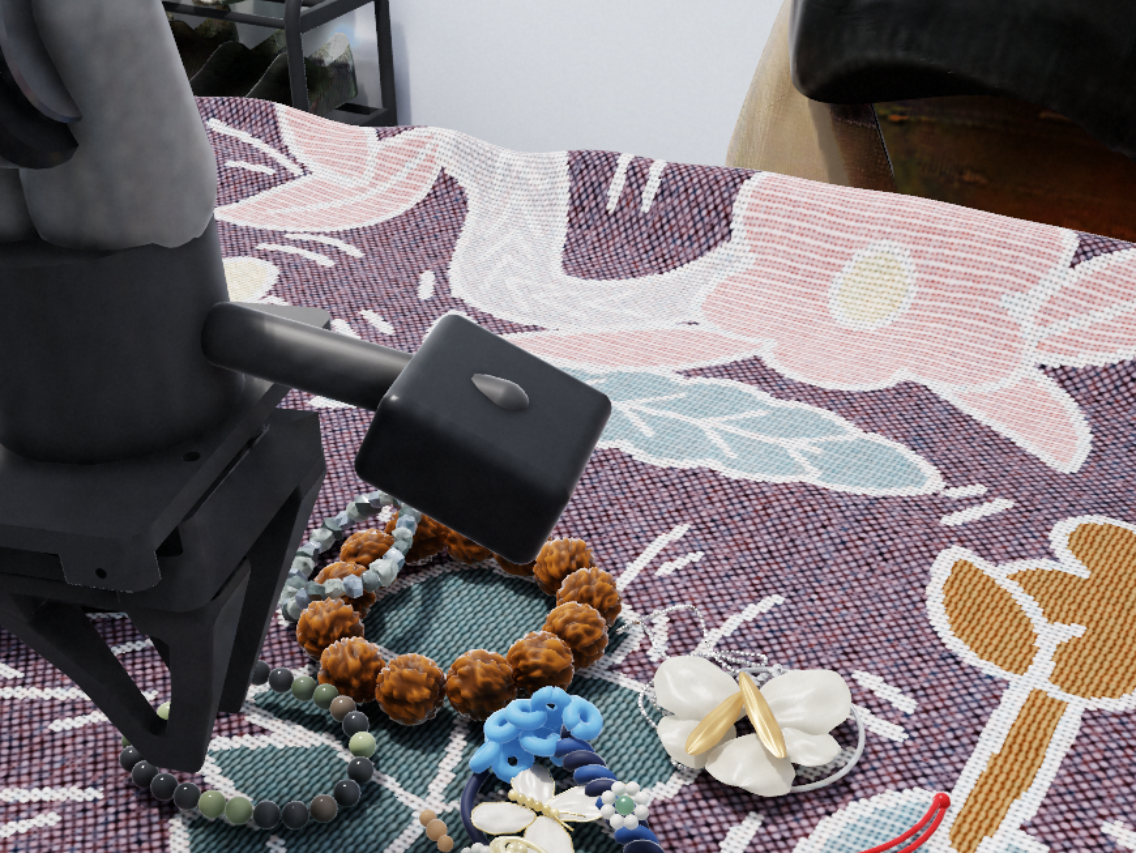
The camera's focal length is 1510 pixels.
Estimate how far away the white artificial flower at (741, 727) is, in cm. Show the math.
Real size ~ 4.8 cm
Edge pixels: (662, 719), (832, 737)
Apparent size = sqrt((832 - 662)**2 + (737 - 719)**2) = 171 px
Distance from the camera = focal length * real size / apparent size = 1510 * 4.8 / 171 = 42.4 cm
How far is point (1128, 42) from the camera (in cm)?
77.0
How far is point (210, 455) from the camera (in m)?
0.316
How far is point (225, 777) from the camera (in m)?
0.429
